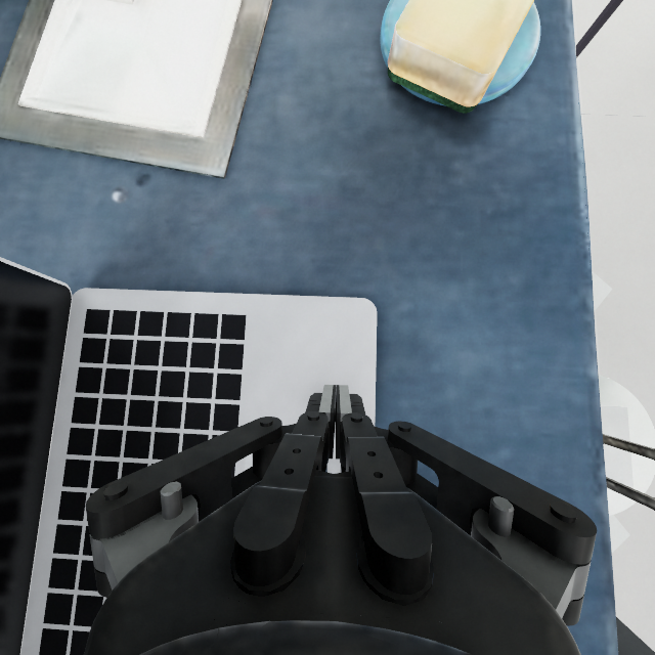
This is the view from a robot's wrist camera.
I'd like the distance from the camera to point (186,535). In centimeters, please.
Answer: approx. 6.0 centimeters
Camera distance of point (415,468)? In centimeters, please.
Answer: approx. 10.1 centimeters
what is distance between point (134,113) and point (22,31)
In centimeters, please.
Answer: approx. 12.7 centimeters
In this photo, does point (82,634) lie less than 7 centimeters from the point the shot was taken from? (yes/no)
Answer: no
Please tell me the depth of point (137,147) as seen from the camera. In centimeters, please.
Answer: approx. 20.2 centimeters
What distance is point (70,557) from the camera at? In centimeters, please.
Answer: approx. 16.5 centimeters
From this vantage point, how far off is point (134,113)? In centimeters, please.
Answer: approx. 20.1 centimeters
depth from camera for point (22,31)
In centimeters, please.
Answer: approx. 21.6 centimeters
